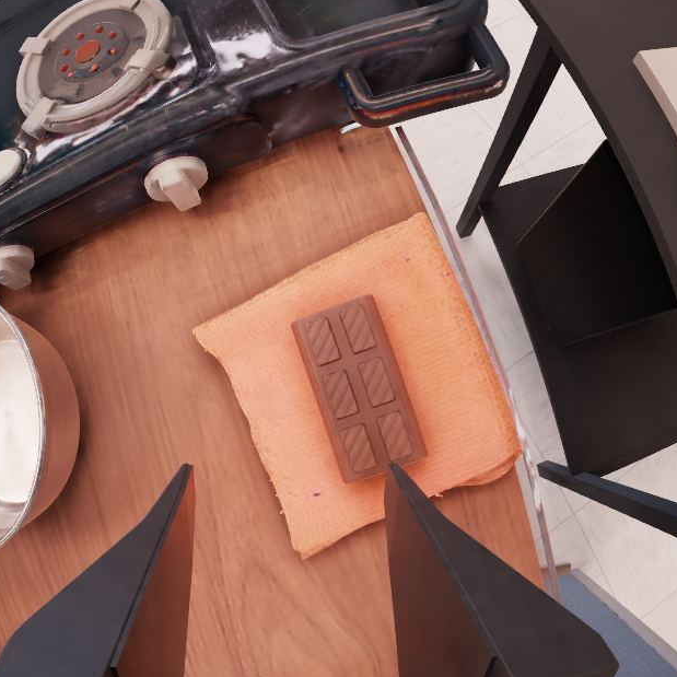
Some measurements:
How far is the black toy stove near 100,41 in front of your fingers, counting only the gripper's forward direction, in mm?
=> 103 millimeters
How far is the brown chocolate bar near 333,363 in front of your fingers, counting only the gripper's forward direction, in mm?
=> 58 millimeters
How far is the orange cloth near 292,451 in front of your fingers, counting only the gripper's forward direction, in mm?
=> 60 millimeters
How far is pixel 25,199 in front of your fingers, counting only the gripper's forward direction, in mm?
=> 86 millimeters
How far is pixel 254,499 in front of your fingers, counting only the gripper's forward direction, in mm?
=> 64 millimeters
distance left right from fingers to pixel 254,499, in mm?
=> 12 millimeters left
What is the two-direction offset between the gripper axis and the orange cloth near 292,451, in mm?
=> 4 millimeters right, then 20 millimeters down
